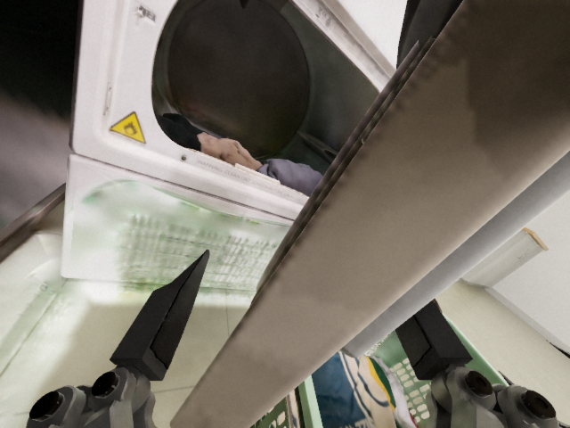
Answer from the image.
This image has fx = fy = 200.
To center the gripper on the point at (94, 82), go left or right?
Left.
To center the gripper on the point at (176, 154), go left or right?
Left.
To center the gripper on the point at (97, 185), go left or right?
Left.
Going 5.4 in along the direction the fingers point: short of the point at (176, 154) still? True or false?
True.
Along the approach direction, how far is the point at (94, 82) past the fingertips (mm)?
251 mm.
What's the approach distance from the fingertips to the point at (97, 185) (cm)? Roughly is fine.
24 cm.
